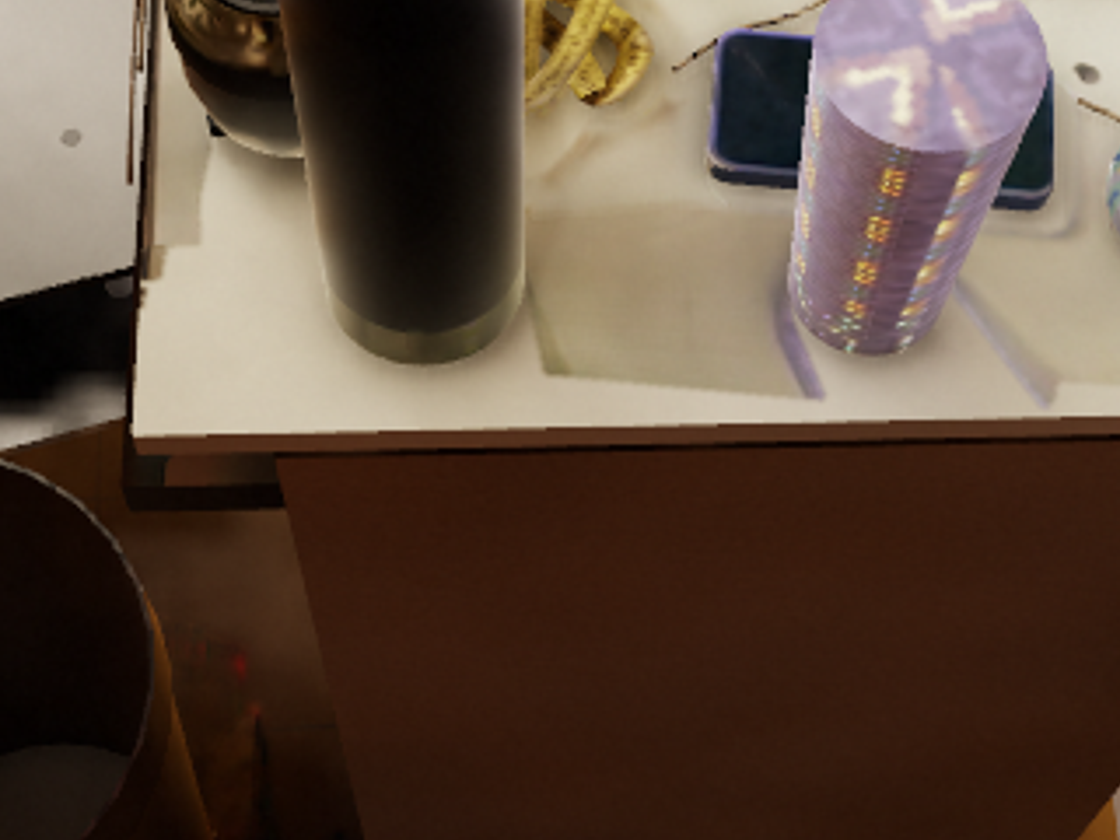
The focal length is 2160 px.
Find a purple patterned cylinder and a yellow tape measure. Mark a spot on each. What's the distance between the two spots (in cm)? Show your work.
Purple patterned cylinder: at (964, 106), depth ≈ 79.9 cm
Yellow tape measure: at (575, 64), depth ≈ 99.5 cm
Difference in the image plane ≈ 15.5 cm
Depth difference = 99.5 − 79.9 = 19.6 cm
Distance = √(difference in the image plane² + depth difference²) = √(15.5² + 19.6²) = 25.0 cm
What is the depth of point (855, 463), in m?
0.982
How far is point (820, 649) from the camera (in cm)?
119.1
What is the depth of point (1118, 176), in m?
0.981
